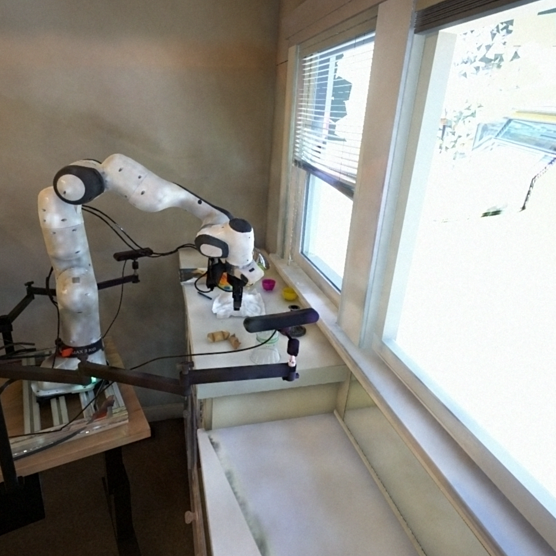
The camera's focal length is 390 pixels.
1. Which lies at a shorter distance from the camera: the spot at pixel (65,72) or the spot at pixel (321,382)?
spot at pixel (321,382)
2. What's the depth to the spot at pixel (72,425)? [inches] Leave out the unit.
44.7
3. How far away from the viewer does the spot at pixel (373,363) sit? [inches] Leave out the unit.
41.8
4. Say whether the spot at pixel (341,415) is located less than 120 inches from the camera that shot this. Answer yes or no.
Yes.
